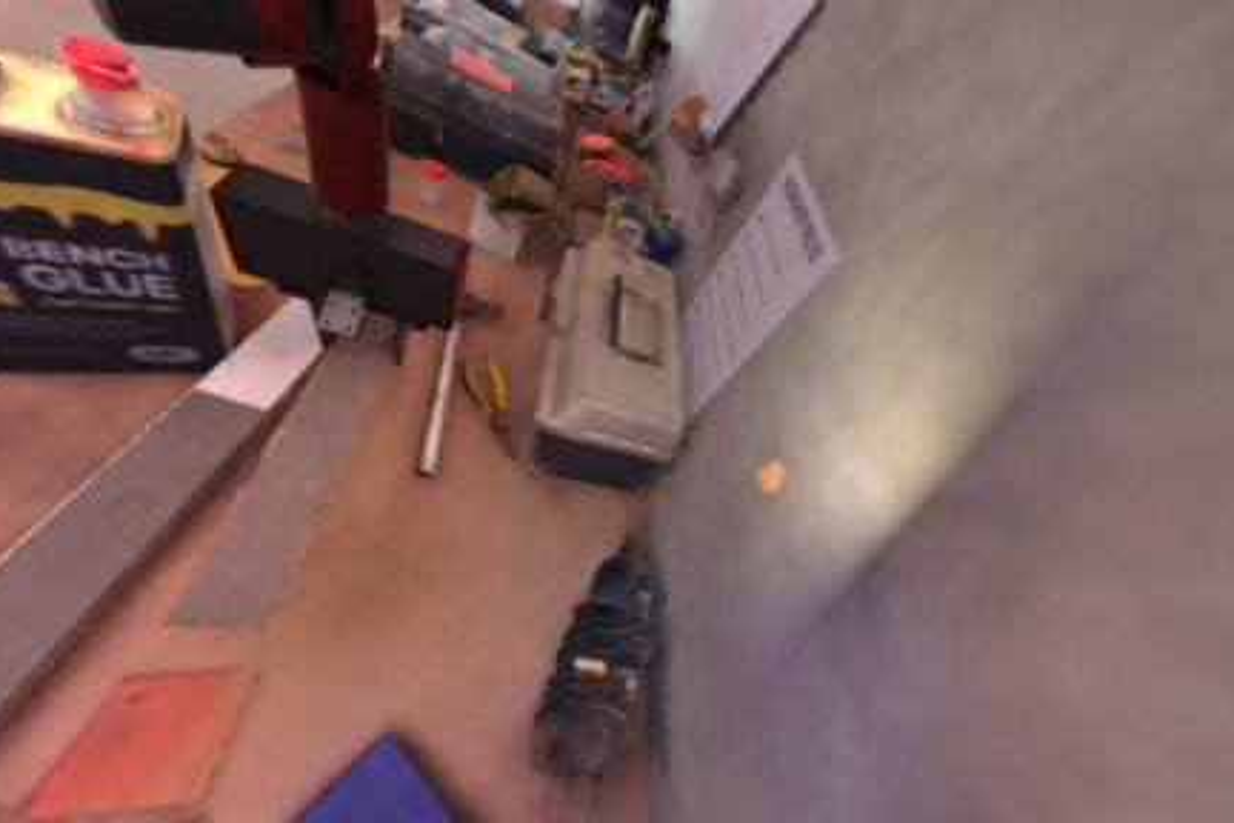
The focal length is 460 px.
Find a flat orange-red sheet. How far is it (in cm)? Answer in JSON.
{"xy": [138, 764], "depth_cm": 31.7}
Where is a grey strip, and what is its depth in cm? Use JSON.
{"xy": [327, 432], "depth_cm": 40.4}
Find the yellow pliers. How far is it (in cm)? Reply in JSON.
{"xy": [495, 421], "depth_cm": 60.5}
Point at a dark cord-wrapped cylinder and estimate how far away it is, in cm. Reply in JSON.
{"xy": [567, 750], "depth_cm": 38.2}
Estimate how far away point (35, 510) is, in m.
0.37
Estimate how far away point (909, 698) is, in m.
0.25
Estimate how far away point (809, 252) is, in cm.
44.3
